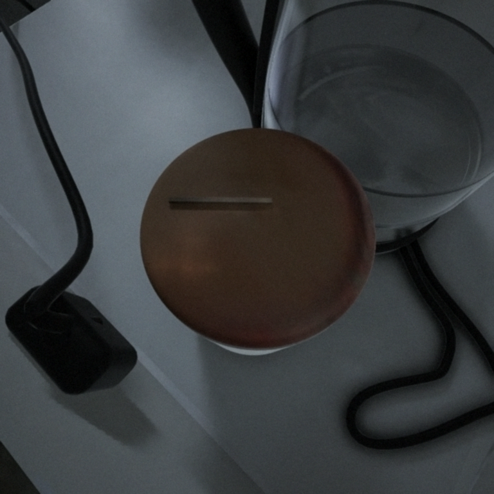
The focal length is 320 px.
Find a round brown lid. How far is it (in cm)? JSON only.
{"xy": [303, 231], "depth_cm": 12.8}
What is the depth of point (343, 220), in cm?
12.9
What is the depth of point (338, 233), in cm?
12.8
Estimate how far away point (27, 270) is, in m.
0.198
